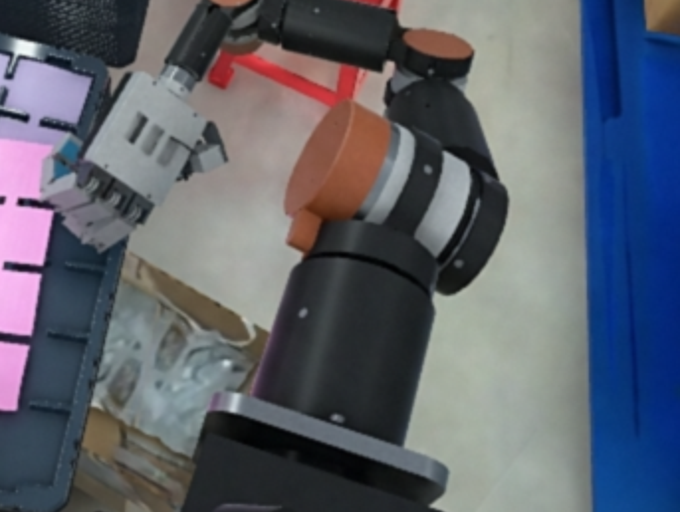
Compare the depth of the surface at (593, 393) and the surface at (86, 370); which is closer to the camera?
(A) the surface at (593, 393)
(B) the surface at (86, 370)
(B) the surface at (86, 370)

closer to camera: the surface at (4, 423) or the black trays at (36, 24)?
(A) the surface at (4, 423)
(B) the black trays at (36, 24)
(A) the surface at (4, 423)

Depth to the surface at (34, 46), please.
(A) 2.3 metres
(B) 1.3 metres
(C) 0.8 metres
(B) 1.3 metres

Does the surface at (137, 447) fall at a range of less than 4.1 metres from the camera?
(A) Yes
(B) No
(A) Yes

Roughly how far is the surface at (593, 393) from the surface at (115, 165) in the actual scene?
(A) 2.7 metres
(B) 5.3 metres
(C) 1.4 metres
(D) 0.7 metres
(C) 1.4 metres

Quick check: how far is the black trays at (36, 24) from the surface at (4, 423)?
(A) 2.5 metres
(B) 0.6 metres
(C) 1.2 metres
(B) 0.6 metres

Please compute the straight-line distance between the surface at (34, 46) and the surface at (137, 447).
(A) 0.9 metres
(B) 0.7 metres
(B) 0.7 metres

